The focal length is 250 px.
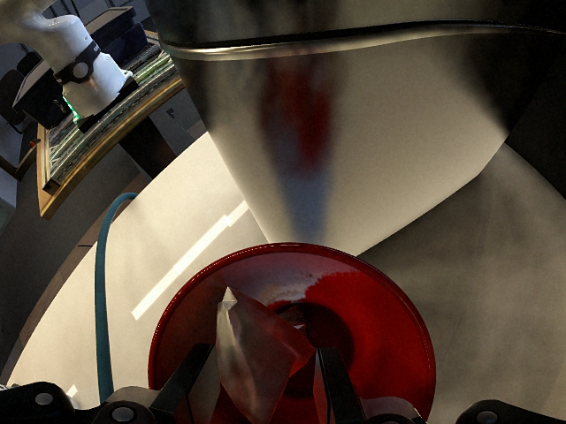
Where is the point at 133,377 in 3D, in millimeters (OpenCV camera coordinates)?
(-131, 146, 155)

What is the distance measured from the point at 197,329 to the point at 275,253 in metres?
0.047

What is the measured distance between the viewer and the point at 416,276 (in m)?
0.167

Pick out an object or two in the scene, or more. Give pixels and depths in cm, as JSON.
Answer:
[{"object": "cable", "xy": [104, 355], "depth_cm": 9.0}]

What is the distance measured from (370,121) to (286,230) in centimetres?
6.3

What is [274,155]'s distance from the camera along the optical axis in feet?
0.189

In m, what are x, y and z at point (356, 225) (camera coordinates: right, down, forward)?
(0.034, 0.006, 0.111)

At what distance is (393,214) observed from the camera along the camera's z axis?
130 millimetres

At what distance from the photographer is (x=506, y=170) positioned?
0.627 ft

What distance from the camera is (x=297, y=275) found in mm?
94

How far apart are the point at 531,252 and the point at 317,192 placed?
25.1 centimetres

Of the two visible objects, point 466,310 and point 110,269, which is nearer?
point 466,310

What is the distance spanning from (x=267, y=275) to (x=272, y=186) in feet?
0.122

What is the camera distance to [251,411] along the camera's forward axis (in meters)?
0.078

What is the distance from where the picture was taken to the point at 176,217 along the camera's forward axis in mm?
218

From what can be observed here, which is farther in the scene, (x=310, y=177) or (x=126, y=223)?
(x=126, y=223)

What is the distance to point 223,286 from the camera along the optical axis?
0.276 feet

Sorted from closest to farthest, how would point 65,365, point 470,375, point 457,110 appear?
1. point 457,110
2. point 470,375
3. point 65,365
